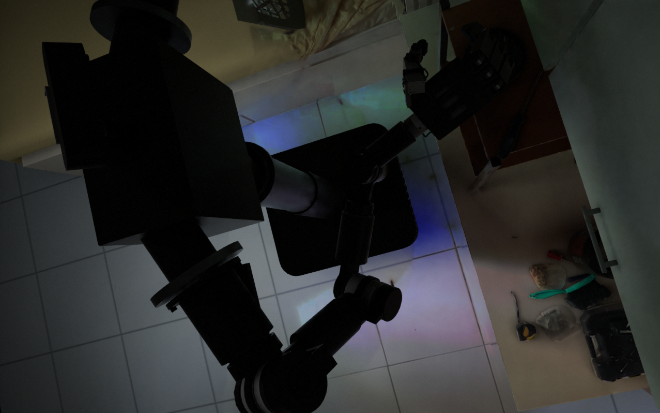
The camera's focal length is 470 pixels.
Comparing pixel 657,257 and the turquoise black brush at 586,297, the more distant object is the turquoise black brush at 586,297.
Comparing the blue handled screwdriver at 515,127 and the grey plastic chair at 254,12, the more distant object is the grey plastic chair.
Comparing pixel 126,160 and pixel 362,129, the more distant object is pixel 362,129.
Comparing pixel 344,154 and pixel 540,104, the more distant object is pixel 344,154.
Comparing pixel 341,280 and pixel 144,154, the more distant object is pixel 341,280.
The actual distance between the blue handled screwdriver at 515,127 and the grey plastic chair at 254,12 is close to 120.5 centimetres.
